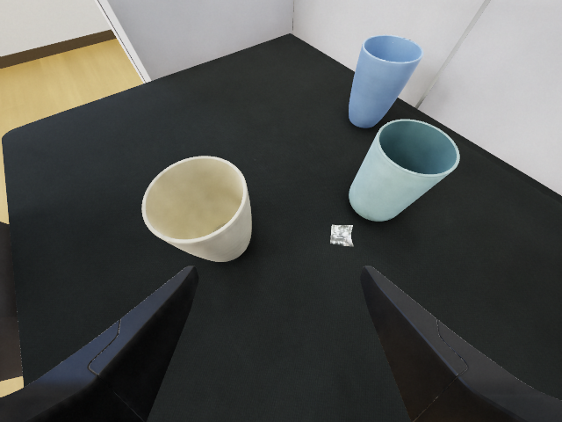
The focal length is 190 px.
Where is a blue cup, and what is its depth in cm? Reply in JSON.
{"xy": [401, 54], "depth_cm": 28.2}
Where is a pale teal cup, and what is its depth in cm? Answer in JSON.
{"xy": [409, 168], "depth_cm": 22.7}
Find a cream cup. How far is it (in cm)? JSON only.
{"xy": [219, 216], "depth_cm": 24.0}
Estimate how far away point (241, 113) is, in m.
0.357
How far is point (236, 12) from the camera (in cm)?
42.6
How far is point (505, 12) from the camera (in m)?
0.236
